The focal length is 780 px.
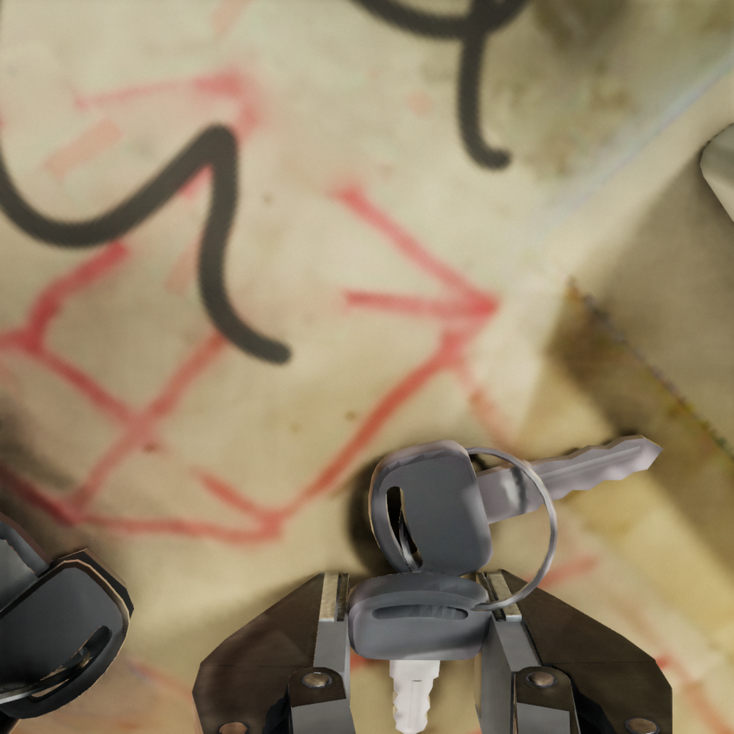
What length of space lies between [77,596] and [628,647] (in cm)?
9.3

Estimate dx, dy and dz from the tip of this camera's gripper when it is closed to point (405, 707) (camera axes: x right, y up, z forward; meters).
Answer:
(-0.001, -0.015, 0.005)

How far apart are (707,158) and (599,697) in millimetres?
82

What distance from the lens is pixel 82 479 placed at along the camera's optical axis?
0.15 m

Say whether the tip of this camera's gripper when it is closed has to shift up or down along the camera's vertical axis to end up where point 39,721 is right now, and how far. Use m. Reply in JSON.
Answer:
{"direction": "down", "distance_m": 0.023}

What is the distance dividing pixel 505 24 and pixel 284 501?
0.299ft

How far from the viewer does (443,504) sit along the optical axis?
0.448 ft

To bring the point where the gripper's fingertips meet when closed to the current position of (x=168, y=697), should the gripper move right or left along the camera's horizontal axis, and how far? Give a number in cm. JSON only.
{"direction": "left", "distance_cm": 5.2}

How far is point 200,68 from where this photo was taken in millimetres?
120

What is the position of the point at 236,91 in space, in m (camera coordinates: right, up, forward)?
(-0.020, 0.043, 0.121)

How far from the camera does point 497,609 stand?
13.7 cm

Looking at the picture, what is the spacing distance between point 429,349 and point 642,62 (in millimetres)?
56

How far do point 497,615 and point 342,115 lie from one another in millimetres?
87

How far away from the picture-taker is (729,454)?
0.477ft

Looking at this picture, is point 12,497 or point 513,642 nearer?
point 513,642

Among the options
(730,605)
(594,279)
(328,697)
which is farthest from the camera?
(730,605)

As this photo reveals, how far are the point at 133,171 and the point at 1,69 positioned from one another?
0.079ft

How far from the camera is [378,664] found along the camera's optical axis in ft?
0.54

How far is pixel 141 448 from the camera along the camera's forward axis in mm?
145

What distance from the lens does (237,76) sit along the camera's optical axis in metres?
0.12

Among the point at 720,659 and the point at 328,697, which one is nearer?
the point at 328,697

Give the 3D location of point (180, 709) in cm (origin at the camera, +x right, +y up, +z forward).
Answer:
(-4.0, -7.4, 16.9)

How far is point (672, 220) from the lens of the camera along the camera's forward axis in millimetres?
129

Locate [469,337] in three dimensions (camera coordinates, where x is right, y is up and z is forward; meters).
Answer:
(0.018, 0.005, 0.136)

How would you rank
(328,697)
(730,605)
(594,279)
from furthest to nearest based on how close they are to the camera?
(730,605)
(594,279)
(328,697)

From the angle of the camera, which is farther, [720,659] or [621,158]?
[720,659]

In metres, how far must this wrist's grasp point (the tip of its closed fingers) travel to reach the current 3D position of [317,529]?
0.03
